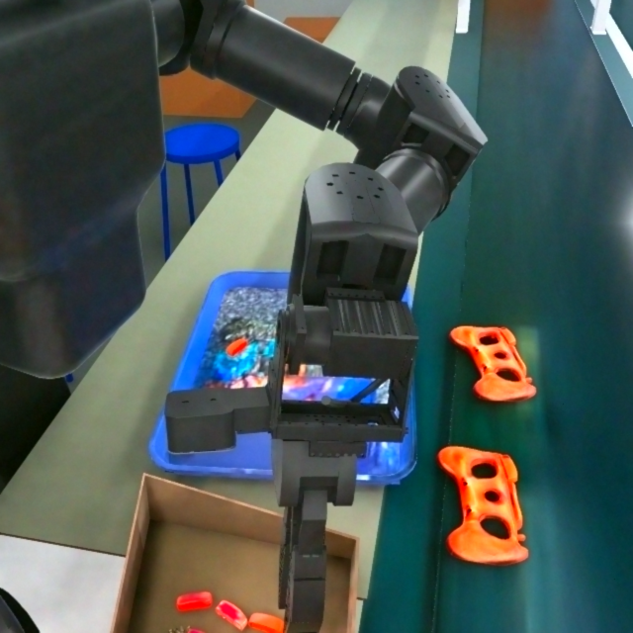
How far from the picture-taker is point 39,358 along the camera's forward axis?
2.059ft

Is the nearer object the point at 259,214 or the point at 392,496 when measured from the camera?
the point at 392,496

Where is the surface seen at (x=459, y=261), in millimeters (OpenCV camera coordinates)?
(244, -94, 1113)

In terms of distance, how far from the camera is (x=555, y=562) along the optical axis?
2.162 feet

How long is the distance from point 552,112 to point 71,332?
1409mm

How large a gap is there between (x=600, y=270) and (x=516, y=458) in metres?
0.45

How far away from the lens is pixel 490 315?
98.6 centimetres

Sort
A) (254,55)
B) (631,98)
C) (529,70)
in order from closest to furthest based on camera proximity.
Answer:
1. (254,55)
2. (631,98)
3. (529,70)

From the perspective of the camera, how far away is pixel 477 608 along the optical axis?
0.62 metres

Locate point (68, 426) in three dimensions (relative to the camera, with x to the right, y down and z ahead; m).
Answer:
(-0.318, 0.141, 0.835)

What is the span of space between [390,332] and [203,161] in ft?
6.33

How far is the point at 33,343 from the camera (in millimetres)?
616

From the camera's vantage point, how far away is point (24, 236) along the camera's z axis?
1.678ft

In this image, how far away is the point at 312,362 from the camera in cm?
44.8

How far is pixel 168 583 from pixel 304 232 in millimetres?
395

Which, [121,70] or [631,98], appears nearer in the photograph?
[121,70]

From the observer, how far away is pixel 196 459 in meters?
0.78
